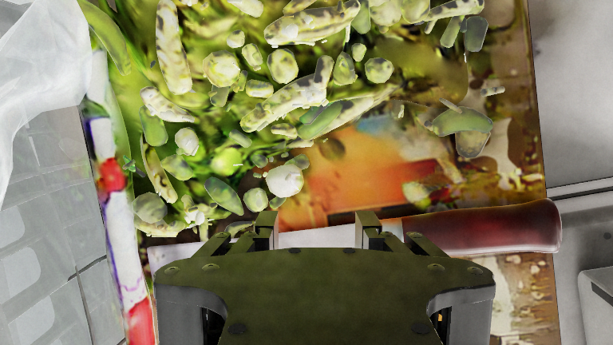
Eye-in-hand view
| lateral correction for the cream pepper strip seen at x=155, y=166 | left |
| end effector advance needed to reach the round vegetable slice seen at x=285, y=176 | 13.6 centimetres |
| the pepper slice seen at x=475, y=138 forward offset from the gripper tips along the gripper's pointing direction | 12.9 centimetres |
